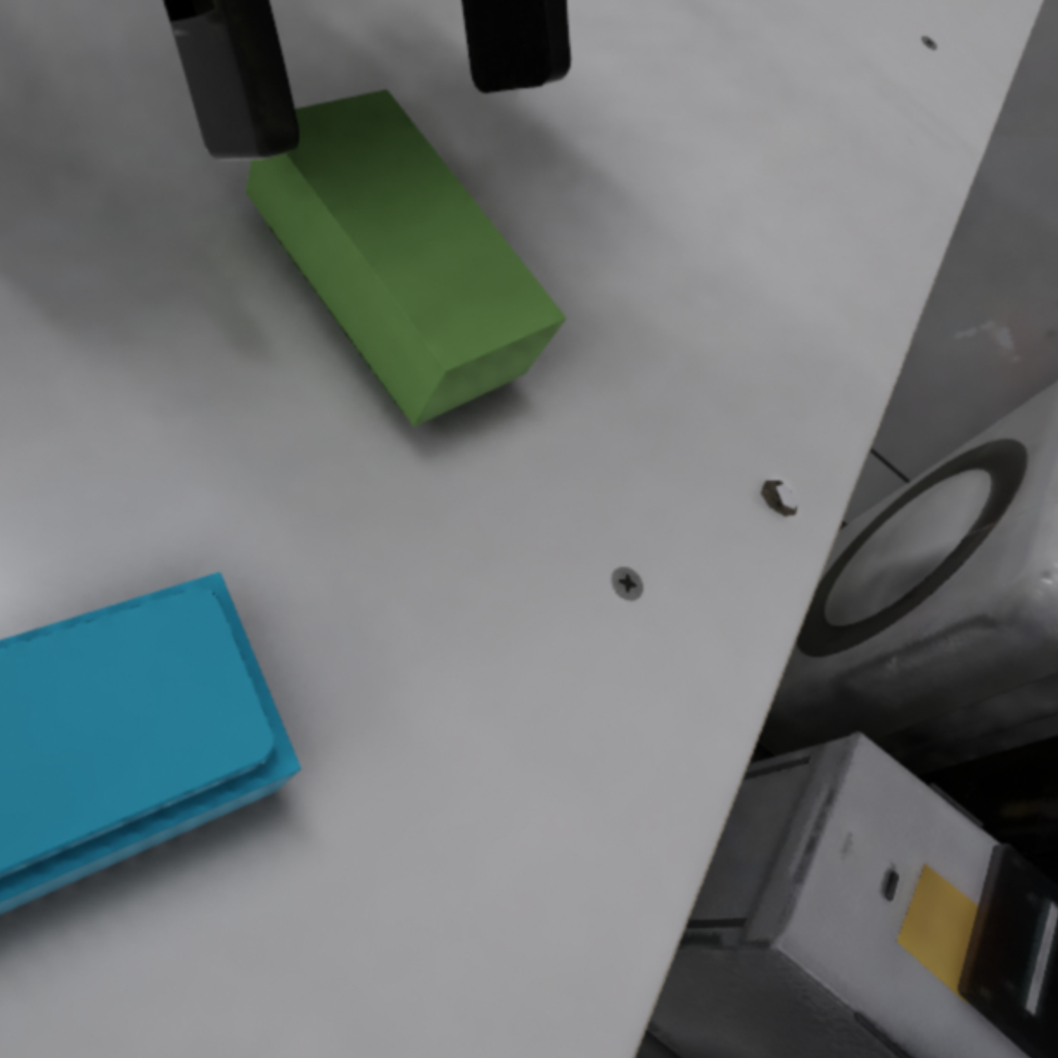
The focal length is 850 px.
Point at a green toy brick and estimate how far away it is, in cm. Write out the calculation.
Location: (405, 260)
Endpoints: (327, 307), (470, 195)
Size in the image = sqrt((470 - 327)^2 + (307 - 195)^2) = 182 px
Physical size ≈ 3.7 cm
Depth = focal length * physical size / size in the image = 850 * 3.7 / 182 = 17.3 cm
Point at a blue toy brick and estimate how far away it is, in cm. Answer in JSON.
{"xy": [163, 725], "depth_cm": 11.1}
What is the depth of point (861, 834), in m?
0.69
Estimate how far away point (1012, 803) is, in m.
1.02
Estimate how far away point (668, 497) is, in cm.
18.9
